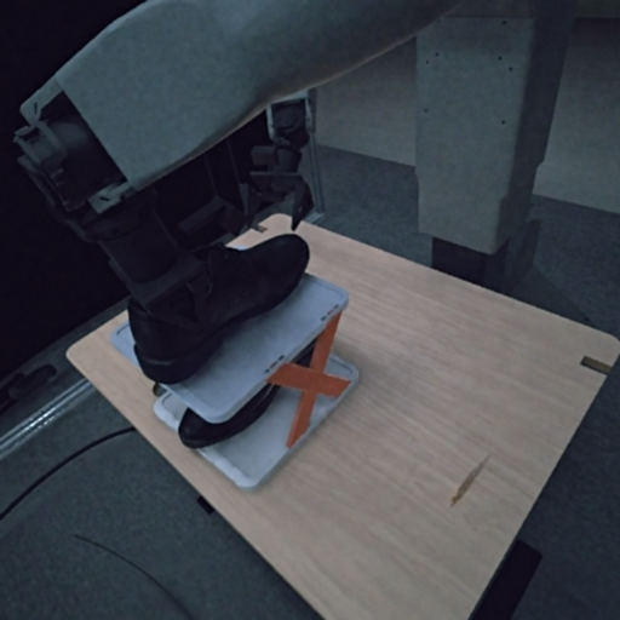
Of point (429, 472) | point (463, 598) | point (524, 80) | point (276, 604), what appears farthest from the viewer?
point (276, 604)

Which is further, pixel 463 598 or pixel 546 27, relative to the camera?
pixel 546 27

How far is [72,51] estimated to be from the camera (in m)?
1.61

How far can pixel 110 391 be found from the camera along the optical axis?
2.649ft

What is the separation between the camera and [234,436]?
2.265ft

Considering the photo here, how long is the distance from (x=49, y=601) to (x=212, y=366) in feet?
3.70

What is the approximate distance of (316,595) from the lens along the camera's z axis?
0.53m

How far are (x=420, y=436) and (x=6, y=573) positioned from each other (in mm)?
1330

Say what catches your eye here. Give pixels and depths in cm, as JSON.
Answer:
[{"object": "black leather shoe", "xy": [271, 273], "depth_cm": 60.7}]

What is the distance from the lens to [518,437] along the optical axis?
0.64 m

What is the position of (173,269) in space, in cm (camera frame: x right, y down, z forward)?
(-12.9, -3.8, 44.1)

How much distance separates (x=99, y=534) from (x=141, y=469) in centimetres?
21.3

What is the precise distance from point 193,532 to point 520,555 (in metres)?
0.87

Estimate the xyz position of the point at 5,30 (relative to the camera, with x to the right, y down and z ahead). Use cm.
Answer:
(-96.5, -88.4, 147.5)

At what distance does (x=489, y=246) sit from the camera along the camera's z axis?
0.87 meters

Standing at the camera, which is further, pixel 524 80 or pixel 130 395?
pixel 130 395

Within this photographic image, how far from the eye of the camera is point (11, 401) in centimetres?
178.2

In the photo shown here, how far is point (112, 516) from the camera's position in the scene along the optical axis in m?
1.40
